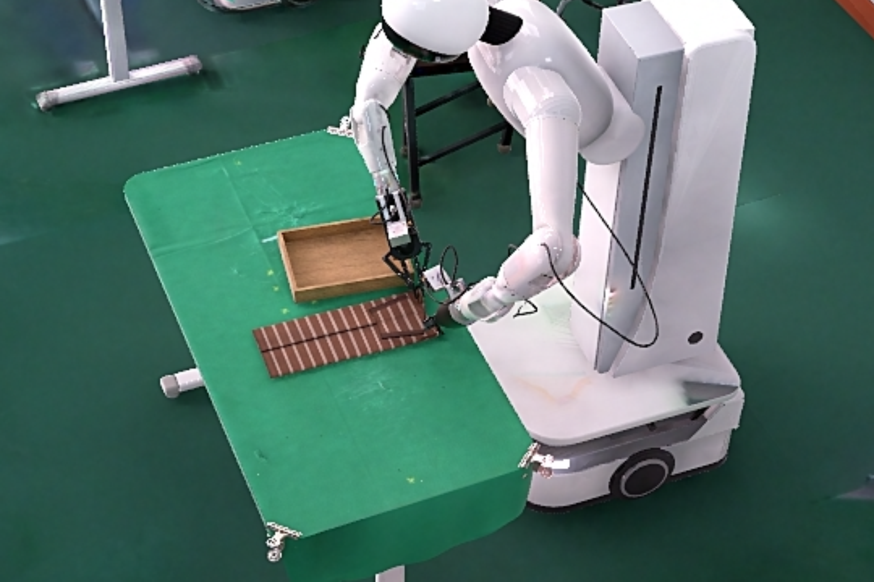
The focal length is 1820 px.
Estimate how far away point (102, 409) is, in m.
4.778
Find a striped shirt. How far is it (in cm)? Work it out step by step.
Position in the image: (347, 337)
Opposite edges: (262, 355), (425, 311)
Apparent size = √((425 − 262)² + (355 − 311)²) = 169 px
True size ≈ 38.4 cm
Distance from the camera = focal length × true size / apparent size = 1820 × 38.4 / 169 = 413.5 cm
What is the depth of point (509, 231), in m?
5.371
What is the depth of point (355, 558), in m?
3.800
